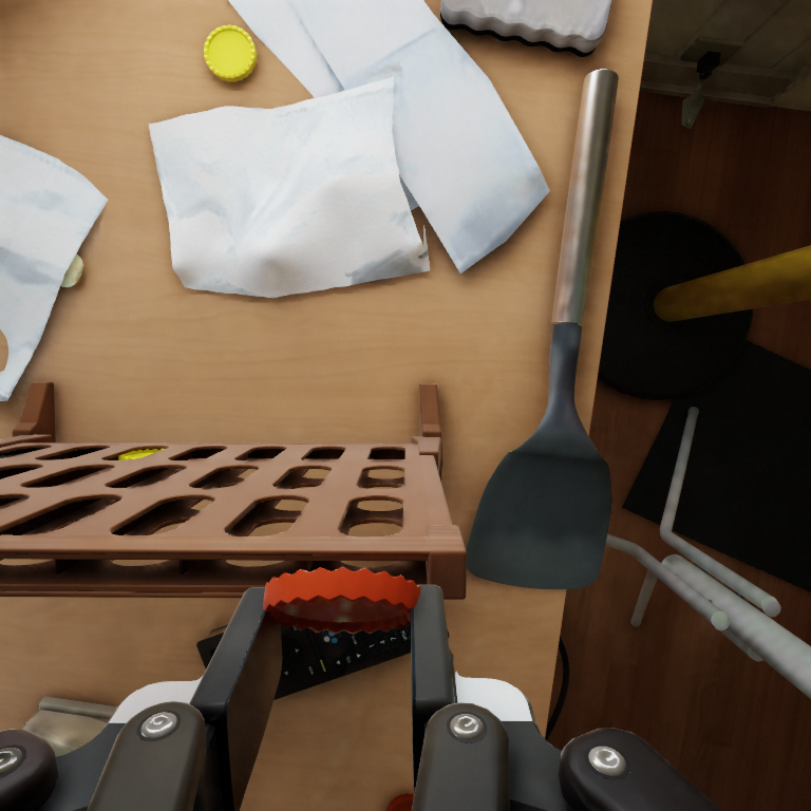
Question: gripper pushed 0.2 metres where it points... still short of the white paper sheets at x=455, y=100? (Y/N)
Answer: Y

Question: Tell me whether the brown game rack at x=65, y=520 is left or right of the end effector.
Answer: Left

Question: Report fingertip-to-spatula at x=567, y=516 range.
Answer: About 0.279 metres

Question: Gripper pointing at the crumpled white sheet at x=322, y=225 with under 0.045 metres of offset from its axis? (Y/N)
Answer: N

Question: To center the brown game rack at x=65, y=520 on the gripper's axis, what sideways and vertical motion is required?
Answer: 0.113 metres to the left; 0.014 metres down

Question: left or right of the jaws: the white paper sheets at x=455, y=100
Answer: Right

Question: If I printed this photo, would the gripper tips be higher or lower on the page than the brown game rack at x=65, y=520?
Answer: Lower

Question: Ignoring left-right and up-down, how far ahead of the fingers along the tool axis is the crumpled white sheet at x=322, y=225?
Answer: About 0.274 metres

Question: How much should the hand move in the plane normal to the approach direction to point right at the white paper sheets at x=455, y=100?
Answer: 0.045 metres to the right; 0.181 metres up

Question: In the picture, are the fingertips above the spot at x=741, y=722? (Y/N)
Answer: Y

